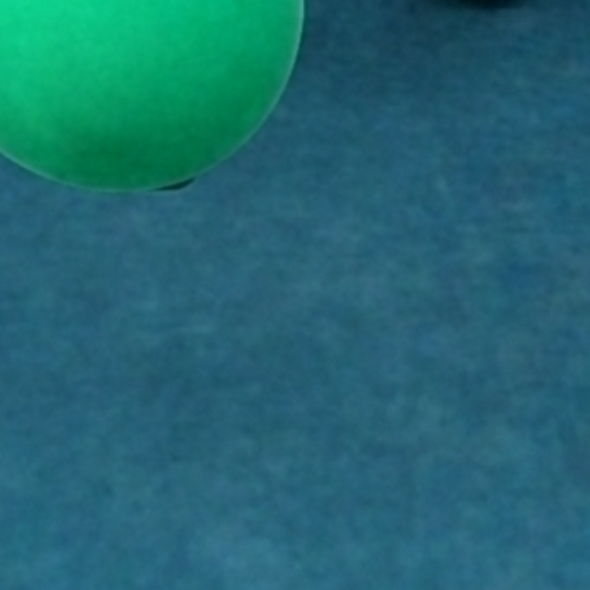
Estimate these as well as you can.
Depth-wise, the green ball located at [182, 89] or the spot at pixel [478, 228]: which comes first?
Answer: The green ball located at [182, 89].
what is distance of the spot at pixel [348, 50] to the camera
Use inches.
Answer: 17.0 inches.
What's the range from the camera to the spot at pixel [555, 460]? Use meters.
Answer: 0.320 meters.
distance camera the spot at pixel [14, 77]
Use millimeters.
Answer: 155 millimeters.
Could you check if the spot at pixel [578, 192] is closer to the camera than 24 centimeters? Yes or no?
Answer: No.
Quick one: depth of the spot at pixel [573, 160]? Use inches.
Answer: 15.6 inches.
